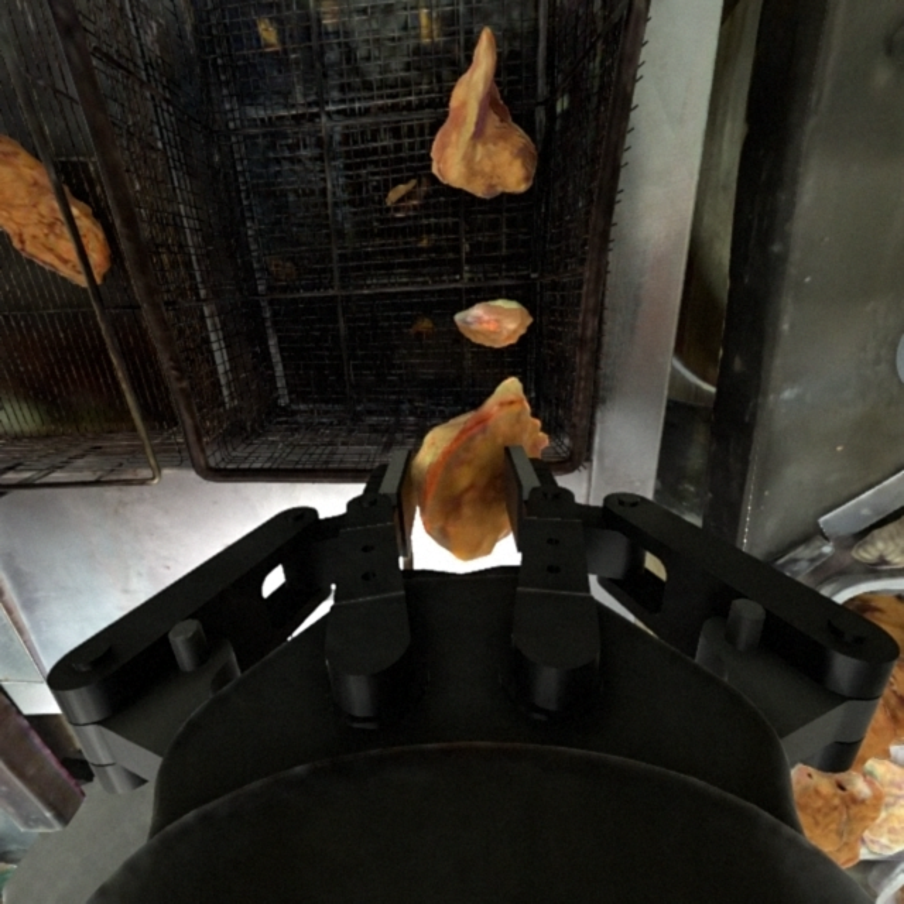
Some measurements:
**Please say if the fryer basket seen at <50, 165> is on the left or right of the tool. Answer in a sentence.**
For alignment with the fryer basket seen at <50, 165>, the direction of travel is left.

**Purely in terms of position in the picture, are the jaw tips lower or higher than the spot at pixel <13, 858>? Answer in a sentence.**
In the picture, the jaw tips appear higher than the spot at pixel <13, 858>.

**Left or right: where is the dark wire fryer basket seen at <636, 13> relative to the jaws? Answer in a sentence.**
Relative to my fingers, the dark wire fryer basket seen at <636, 13> is on my right.

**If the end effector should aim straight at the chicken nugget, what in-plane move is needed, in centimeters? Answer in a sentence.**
Aligning the claw with the chicken nugget in the gripper's frame takes 2.1 cm to the right and 3.4 cm up.

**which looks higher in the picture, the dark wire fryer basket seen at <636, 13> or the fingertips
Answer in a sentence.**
In the picture, the dark wire fryer basket seen at <636, 13> appears higher than the fingertips.

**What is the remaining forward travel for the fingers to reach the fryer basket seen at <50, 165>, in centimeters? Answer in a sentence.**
In the gripper's forward direction, the gap from the tips to the fryer basket seen at <50, 165> measures 11.4 cm.

